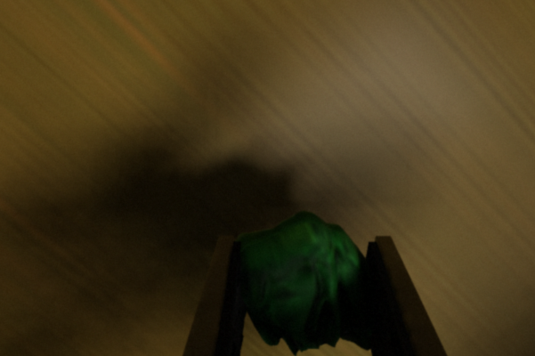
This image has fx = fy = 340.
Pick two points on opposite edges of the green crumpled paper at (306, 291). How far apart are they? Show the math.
True size ≈ 3.7 cm
Edge pixels: (297, 212), (313, 348)
Size in pixels = √((313 − 297)² + (348 − 212)²) = 137 px
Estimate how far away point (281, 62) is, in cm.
14.1
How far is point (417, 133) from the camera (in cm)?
14.8
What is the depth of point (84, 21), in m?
0.135
